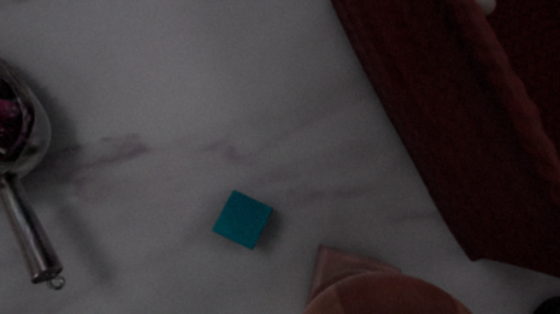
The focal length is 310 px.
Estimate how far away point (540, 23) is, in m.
0.355
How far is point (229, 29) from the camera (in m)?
0.353
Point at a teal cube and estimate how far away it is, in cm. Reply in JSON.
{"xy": [243, 224], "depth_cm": 26.8}
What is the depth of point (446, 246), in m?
0.306
